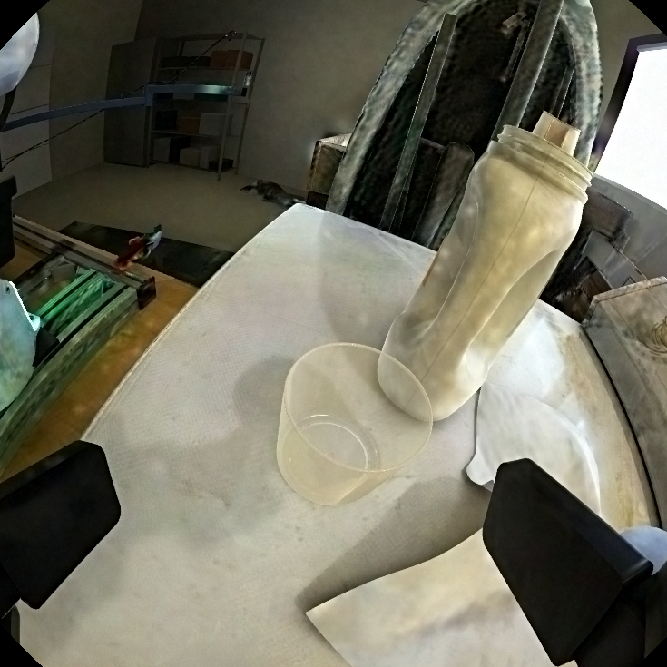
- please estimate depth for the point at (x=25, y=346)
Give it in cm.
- It's 22.2 centimetres away.
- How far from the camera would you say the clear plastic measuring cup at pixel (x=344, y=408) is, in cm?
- Looks like 18.0 centimetres.
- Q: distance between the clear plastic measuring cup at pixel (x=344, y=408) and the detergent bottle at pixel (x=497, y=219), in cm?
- approx 13.5 centimetres
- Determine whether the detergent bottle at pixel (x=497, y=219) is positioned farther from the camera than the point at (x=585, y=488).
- No
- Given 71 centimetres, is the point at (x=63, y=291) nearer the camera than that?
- Yes
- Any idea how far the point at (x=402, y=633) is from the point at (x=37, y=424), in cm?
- Roughly 40.3 centimetres in a straight line.
